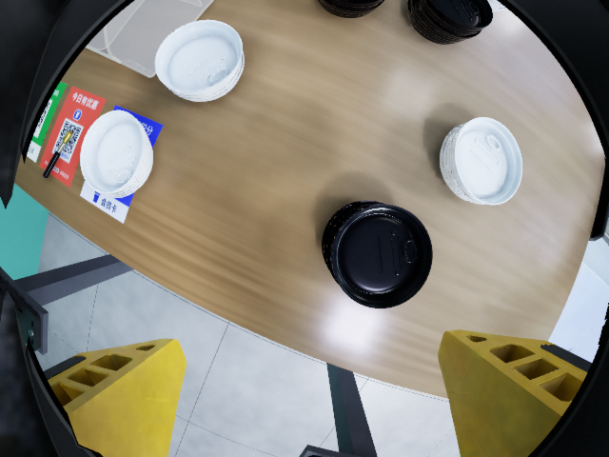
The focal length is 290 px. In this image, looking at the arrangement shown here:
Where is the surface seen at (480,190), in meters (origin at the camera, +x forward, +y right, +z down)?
(0.243, 0.169, -0.036)

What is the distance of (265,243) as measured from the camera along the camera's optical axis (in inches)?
11.23

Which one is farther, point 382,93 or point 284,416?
point 284,416

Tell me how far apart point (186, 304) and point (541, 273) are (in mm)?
1459

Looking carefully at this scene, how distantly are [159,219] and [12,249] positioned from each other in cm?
175.5

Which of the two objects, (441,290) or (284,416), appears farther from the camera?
(284,416)

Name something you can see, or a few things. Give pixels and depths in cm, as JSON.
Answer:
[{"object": "white lid", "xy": [111, 160], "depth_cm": 24.8}, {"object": "black lid", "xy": [393, 236], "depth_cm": 23.6}]

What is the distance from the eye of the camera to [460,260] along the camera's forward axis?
28.7 cm

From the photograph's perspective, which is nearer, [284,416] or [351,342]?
[351,342]

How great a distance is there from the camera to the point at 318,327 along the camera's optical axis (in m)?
0.292

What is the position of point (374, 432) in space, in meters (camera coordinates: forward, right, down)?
(1.440, 0.427, 1.247)

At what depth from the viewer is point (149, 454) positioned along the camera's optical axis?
0.204ft

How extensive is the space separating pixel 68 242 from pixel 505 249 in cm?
197.6

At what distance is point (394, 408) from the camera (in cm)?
142.6

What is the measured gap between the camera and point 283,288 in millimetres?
289

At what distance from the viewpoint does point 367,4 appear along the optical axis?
231 mm

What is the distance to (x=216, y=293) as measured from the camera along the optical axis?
28.9 cm

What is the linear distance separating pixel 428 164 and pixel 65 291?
64.6 cm
